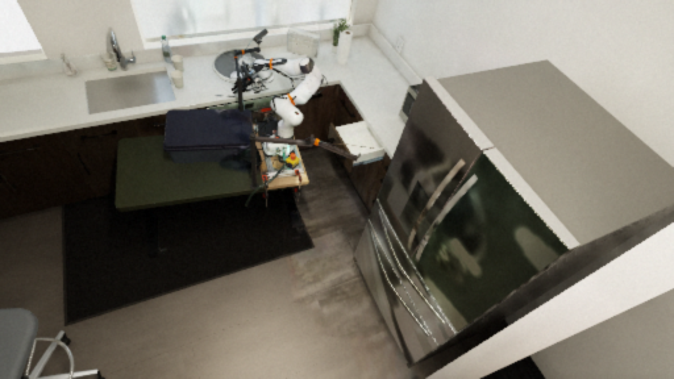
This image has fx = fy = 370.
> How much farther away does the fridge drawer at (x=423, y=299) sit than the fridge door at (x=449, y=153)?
0.5 m
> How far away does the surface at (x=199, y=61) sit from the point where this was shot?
3.0 m
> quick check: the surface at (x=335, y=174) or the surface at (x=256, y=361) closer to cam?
the surface at (x=256, y=361)
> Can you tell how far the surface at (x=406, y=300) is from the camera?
2.3 m
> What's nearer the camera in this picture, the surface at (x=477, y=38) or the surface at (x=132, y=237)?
the surface at (x=477, y=38)
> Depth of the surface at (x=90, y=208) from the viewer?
3.0 m
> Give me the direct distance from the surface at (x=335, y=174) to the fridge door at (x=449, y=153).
2.1 m
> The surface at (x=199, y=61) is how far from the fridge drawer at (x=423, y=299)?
2.5 m
